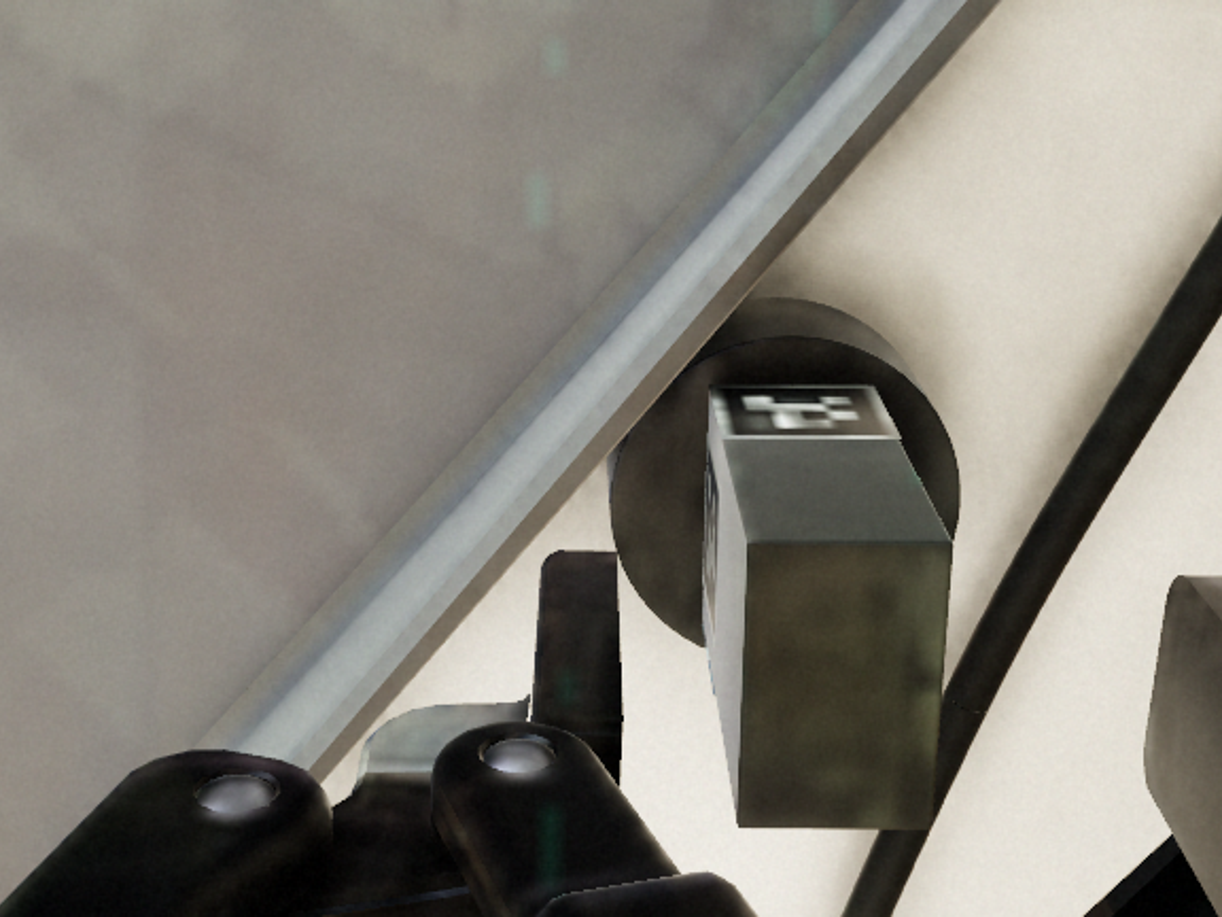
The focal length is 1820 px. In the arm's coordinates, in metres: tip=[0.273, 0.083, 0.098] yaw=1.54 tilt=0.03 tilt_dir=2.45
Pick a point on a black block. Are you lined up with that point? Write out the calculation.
Black block: at (800, 410)
Where the gripper would land: (815, 466)
Error right in the picture: about -0.004 m
Error up in the picture: about 0.010 m
Picture right, in the arm's axes = (cos(yaw), sin(yaw)) = (cos(1.54), sin(1.54)) = (0.031, 1.000)
Picture up, in the arm's axes = (-sin(yaw), cos(yaw)) = (-1.000, 0.031)
Move = error right * picture right + error up * picture up = -0.004 * (0.031, 1.000) + 0.010 * (-1.000, 0.031) = (-0.010, -0.004) m
New position = tip + move = (0.273, 0.083) + (-0.010, -0.004) = (0.263, 0.079) m
Length of the move = sqrt((-0.010)^2 + (-0.004)^2) = 0.011 m
Lined up (within 0.02 m)? 0.011 < 0.02, so yes
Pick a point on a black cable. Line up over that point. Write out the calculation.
Black cable: at (1159, 364)
Where the gripper would land: (815, 466)
Error right in the picture: about 0.041 m
Error up in the picture: about 0.012 m
Picture right, in the arm's axes = (cos(yaw), sin(yaw)) = (cos(1.54), sin(1.54)) = (0.031, 1.000)
Picture up, in the arm's axes = (-sin(yaw), cos(yaw)) = (-1.000, 0.031)
Move = error right * picture right + error up * picture up = 0.041 * (0.031, 1.000) + 0.012 * (-1.000, 0.031) = (-0.011, 0.041) m
New position = tip + move = (0.273, 0.083) + (-0.011, 0.041) = (0.262, 0.124) m
Length of the move = sqrt((-0.011)^2 + 0.041^2) = 0.042 m
Already lined up (within 0.02 m)? 0.042 >= 0.02, so no
